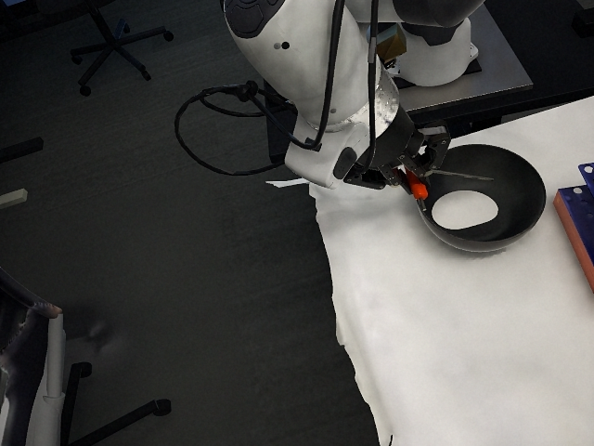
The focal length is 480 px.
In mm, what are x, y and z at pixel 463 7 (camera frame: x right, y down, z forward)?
(123, -158, 350)

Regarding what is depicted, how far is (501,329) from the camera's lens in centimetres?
60.8

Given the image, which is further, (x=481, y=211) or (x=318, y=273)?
(x=318, y=273)

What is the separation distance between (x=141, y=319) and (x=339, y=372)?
770 mm

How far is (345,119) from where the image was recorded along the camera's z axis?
421mm

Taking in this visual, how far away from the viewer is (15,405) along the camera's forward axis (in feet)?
3.458

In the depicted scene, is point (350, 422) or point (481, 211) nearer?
point (481, 211)

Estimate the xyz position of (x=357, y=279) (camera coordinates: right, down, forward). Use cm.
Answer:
(8.4, 7.8, 65.9)

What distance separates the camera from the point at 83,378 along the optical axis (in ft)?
5.513

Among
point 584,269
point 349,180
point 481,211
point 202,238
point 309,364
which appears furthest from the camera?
point 202,238

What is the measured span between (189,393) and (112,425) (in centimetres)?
24.6

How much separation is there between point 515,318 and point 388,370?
7.14 inches

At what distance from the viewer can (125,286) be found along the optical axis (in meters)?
1.875

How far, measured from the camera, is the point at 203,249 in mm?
1904

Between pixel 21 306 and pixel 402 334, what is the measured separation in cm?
88.8

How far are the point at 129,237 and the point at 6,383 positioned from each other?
102.5 cm

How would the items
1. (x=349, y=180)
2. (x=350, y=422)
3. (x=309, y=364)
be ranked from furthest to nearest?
(x=309, y=364)
(x=350, y=422)
(x=349, y=180)

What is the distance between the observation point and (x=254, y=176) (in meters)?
2.080

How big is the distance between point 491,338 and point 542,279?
115 millimetres

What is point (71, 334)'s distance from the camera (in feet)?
5.890

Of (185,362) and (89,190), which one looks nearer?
(185,362)

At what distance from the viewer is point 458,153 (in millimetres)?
715

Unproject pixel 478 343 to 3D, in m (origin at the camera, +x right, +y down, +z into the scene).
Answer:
(0.228, 0.151, 0.598)
